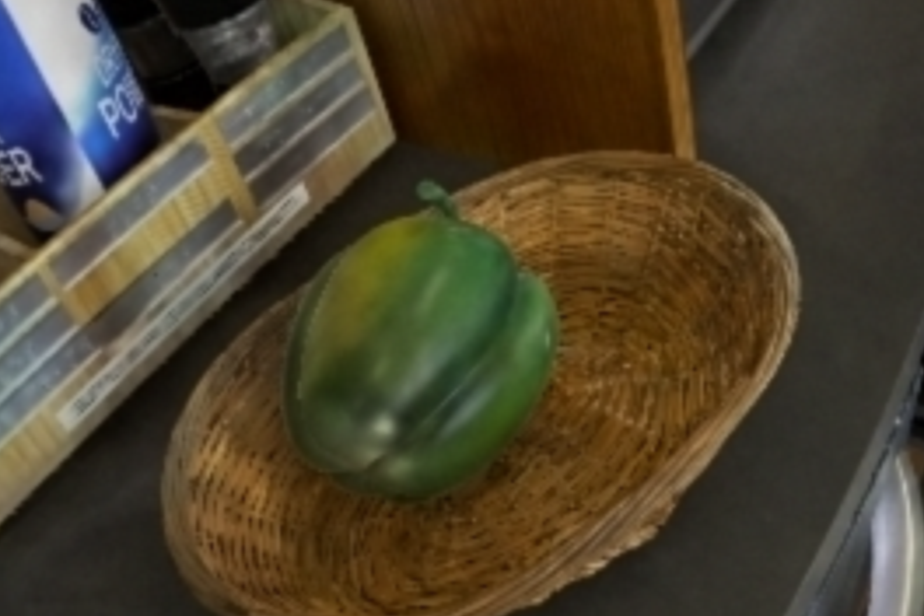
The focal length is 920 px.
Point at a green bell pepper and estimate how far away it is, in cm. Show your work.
Location: (428, 411)
Edges: (308, 463), (514, 257)
Size in pixels = sqrt((514 - 308)**2 + (463 - 257)**2) = 291 px
True size ~ 8.8 cm
Depth = focal length * true size / size in pixels = 920 * 8.8 / 291 = 27.8 cm
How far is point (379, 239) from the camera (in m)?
0.279
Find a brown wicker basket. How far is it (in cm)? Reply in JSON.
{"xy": [617, 365], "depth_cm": 32.7}
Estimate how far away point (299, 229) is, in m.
0.451
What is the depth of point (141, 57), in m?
0.466
